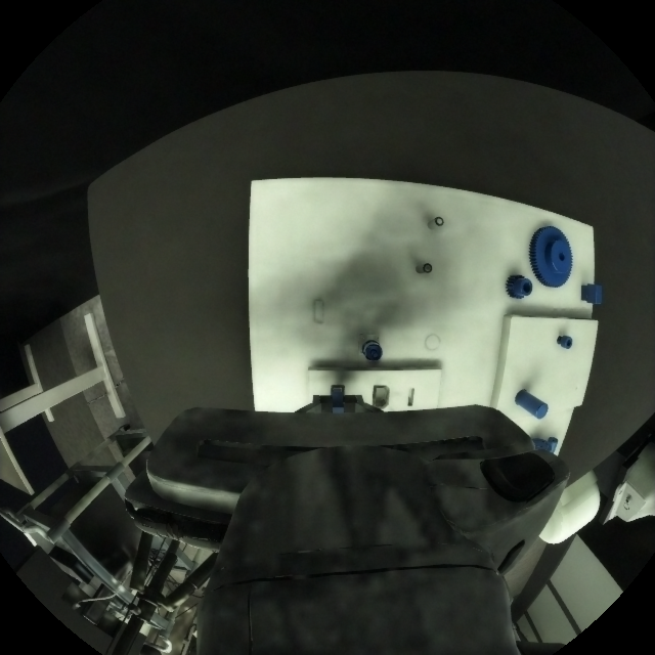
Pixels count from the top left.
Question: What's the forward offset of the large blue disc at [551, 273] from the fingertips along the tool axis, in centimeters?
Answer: 1.4

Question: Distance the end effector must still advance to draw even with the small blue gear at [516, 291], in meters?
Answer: 0.012

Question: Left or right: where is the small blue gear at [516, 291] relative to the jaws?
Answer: right

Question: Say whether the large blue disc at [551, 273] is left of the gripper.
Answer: No.

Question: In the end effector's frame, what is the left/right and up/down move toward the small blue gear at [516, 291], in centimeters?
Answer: right 16.3, up 9.1

